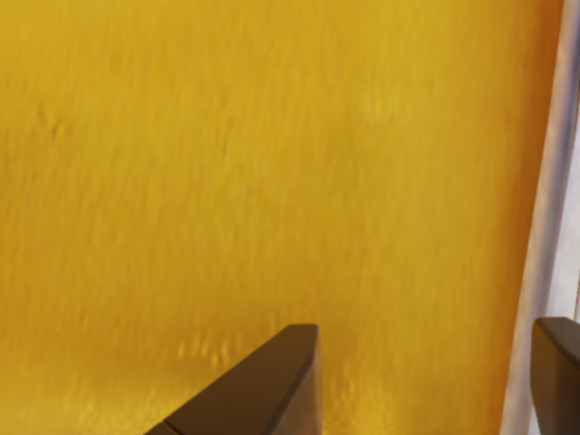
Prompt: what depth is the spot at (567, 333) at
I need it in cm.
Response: 9.8 cm

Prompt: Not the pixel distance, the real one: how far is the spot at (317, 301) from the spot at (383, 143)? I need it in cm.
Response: 3.8 cm

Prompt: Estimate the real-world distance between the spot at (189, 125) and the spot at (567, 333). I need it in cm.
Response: 11.5 cm

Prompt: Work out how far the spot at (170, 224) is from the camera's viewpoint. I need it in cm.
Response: 19.5 cm

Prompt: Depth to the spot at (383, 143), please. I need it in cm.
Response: 18.4 cm

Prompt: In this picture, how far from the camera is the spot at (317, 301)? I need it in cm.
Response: 19.0 cm

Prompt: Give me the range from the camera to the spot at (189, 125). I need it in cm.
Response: 19.4 cm

